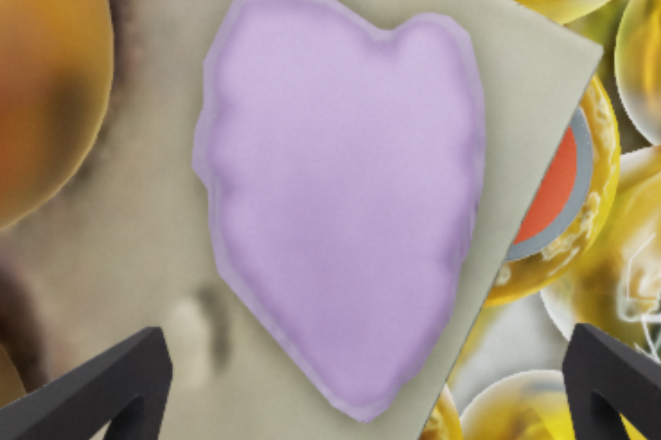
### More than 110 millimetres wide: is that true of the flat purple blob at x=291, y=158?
No

